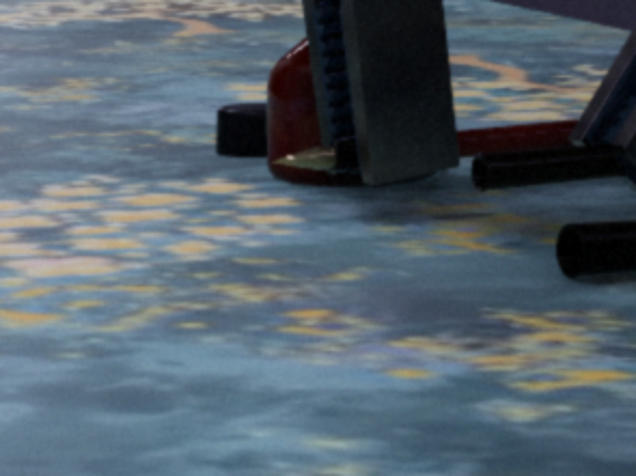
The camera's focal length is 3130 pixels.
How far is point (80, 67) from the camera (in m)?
1.176
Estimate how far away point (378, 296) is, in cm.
64.5
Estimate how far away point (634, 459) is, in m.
0.486
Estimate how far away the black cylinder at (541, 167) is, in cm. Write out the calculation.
Real size ≈ 3.4 cm
Endpoints: (472, 173), (618, 161)
Size in the image = sqrt((618 - 472)^2 + (173 - 161)^2) = 146 px
Depth = focal length * real size / size in the image = 3130 * 3.4 / 146 = 72.9 cm
